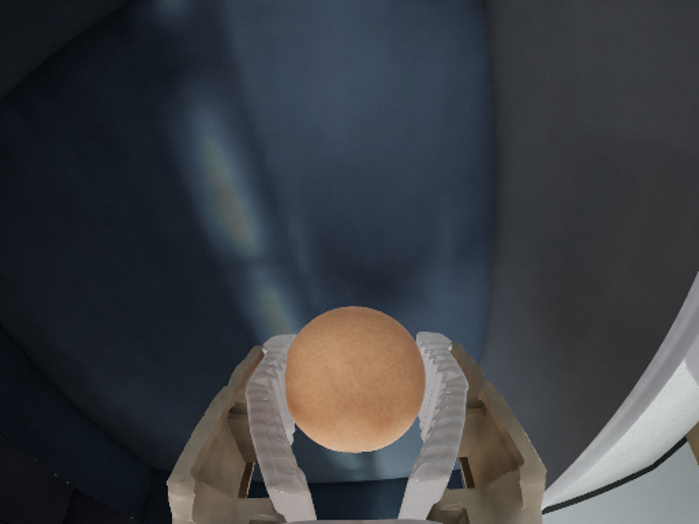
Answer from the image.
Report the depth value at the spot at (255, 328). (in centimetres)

Somewhere near 21.3 cm.

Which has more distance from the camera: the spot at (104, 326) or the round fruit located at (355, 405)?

The spot at (104, 326), I'd say.

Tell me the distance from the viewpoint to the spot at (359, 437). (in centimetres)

Maybe 10.2 cm.

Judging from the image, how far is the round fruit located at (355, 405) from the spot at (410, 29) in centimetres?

They're about 14.2 cm apart.

